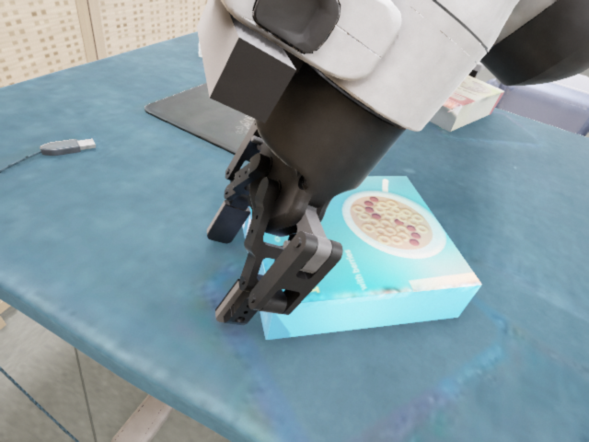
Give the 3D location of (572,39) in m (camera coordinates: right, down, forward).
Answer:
(0.159, -0.104, 0.213)

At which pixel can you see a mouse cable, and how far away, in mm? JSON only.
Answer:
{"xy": [64, 145], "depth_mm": 378}

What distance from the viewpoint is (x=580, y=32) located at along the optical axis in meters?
0.211

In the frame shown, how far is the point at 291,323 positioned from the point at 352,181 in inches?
4.28

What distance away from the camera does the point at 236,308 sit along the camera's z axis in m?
0.235

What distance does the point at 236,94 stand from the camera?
0.146 m

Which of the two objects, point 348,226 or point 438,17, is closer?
point 438,17

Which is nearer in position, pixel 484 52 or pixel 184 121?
pixel 484 52

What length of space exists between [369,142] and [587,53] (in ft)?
0.499

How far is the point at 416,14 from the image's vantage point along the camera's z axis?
0.147 meters

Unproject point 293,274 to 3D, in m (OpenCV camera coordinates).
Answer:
(-0.001, 0.028, 0.194)

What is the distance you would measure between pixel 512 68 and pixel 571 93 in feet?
2.322

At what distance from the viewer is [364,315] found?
0.269 metres

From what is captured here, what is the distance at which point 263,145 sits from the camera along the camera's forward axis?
0.840ft

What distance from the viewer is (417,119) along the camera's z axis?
17.9cm

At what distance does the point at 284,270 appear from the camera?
0.191 meters

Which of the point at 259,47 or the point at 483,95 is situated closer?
the point at 259,47

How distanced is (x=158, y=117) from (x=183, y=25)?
0.903m
